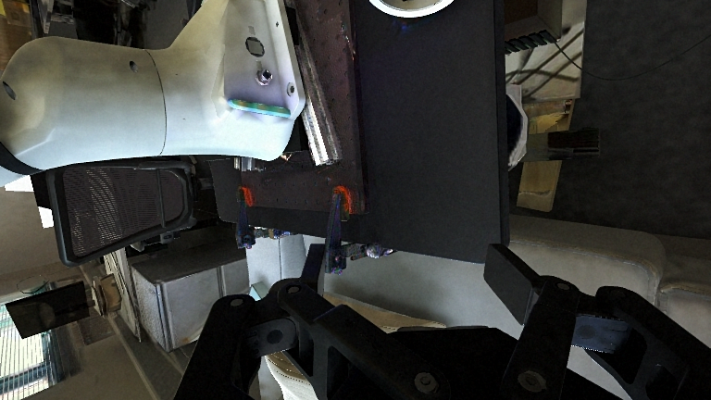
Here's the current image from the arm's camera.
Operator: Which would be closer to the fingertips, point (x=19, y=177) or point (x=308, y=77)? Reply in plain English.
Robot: Point (x=308, y=77) is nearer.
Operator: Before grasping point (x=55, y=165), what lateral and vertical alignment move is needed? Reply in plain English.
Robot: Adjust 29.1 centimeters left and 2.1 centimeters up.
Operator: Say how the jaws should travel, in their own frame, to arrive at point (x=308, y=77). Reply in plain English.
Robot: Move 7.2 centimeters left, 10.1 centimeters up and 25.7 centimeters forward.
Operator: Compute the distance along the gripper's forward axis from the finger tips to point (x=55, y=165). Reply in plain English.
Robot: Estimated 13.4 centimeters.
